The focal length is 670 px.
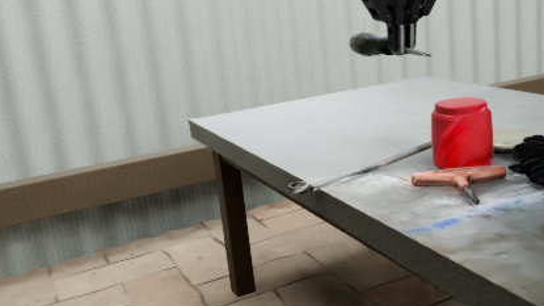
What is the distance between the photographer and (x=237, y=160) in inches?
38.37

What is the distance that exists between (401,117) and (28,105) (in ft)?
2.58

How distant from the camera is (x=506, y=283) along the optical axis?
471 millimetres

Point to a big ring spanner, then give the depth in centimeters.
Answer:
(296,185), 71.9 centimeters

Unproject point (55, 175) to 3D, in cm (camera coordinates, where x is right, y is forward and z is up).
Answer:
(-44.7, 140.1, -4.6)

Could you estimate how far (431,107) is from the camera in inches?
42.26

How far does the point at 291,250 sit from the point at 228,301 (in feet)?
0.72

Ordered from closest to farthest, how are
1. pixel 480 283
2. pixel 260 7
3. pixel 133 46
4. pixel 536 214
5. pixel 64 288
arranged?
pixel 480 283 < pixel 536 214 < pixel 64 288 < pixel 133 46 < pixel 260 7

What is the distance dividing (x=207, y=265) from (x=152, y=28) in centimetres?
52.1

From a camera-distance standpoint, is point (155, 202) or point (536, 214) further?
point (155, 202)

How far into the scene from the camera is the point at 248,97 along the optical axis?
5.207 ft

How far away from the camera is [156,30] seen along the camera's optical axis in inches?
57.41

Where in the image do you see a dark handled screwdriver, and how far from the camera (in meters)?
(363, 42), 0.898 meters

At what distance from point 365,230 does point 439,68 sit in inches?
48.28

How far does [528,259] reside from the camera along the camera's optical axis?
1.670ft

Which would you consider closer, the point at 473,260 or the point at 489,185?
the point at 473,260

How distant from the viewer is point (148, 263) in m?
1.41

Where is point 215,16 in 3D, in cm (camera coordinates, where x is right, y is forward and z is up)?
(-12.6, 151.0, 30.5)

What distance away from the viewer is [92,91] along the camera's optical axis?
1.43 m

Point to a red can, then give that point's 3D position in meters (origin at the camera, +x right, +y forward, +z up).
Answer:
[458,147], at (0.201, 0.725, 0.006)
